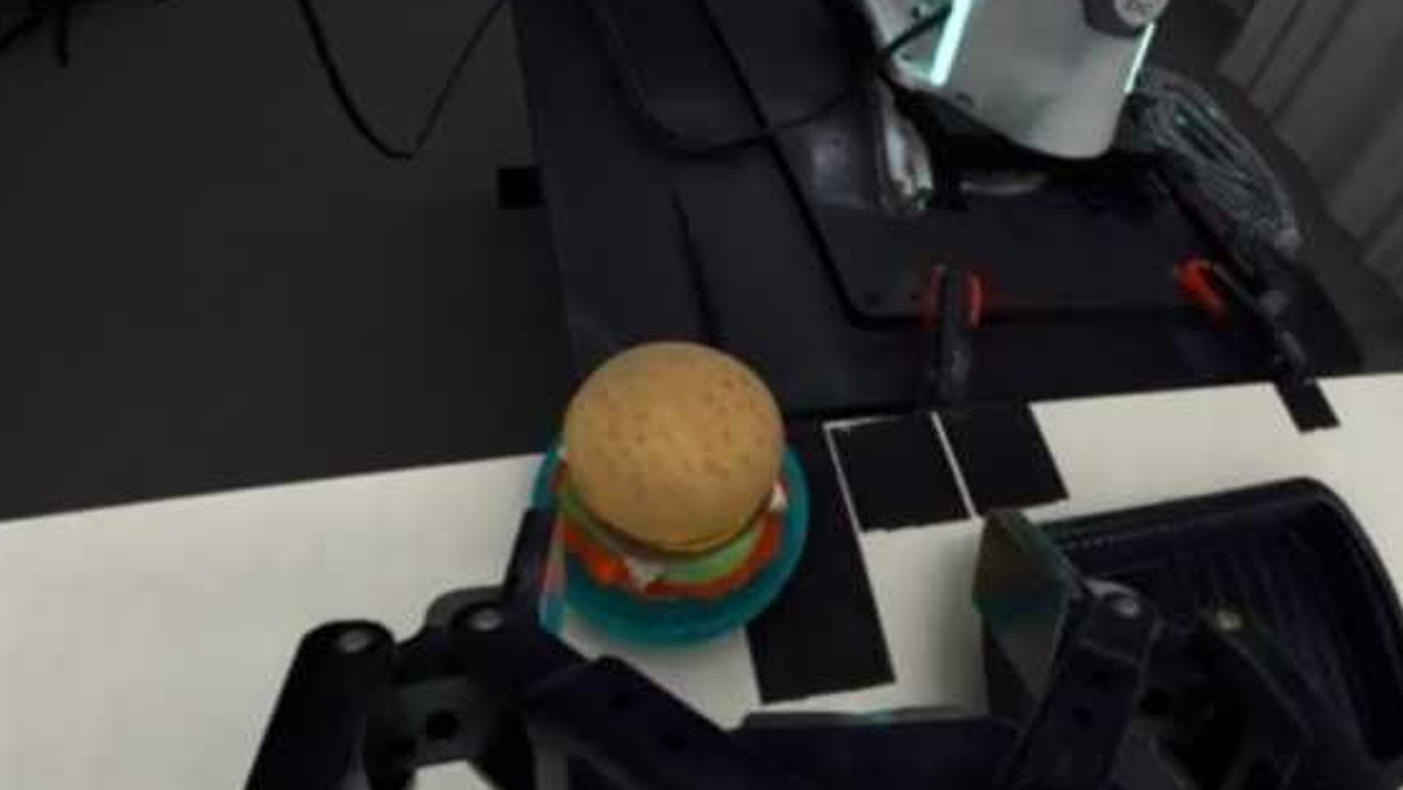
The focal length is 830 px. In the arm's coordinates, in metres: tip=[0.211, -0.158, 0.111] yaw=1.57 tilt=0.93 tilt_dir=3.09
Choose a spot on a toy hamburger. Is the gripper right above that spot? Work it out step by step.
Toy hamburger: at (697, 518)
Going straight down, the gripper lands at: (692, 672)
Gap right in the image: about -0.006 m
Gap up in the image: about 0.027 m
Image right, in the arm's axes = (cos(yaw), sin(yaw)) = (cos(1.57), sin(1.57)) = (0.001, 1.000)
Image up, in the arm's axes = (-sin(yaw), cos(yaw)) = (-1.000, 0.001)
Move = gap right * image right + gap up * image up = -0.006 * (0.001, 1.000) + 0.027 * (-1.000, 0.001) = (-0.027, -0.006) m
Goal = tip + move = (0.211, -0.158) + (-0.027, -0.006) = (0.184, -0.164) m
Length of the move = sqrt((-0.027)^2 + (-0.006)^2) = 0.028 m
Lined up (within 0.02 m)? 0.028 >= 0.02, so no
